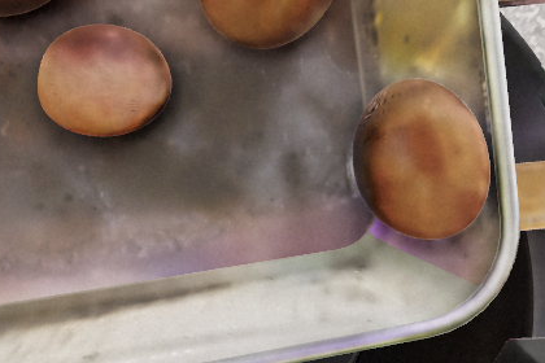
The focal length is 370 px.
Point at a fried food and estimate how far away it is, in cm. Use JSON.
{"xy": [75, 84], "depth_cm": 19.7}
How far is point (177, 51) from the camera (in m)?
0.225
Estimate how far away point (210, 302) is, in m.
0.213
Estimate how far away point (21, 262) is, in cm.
22.5
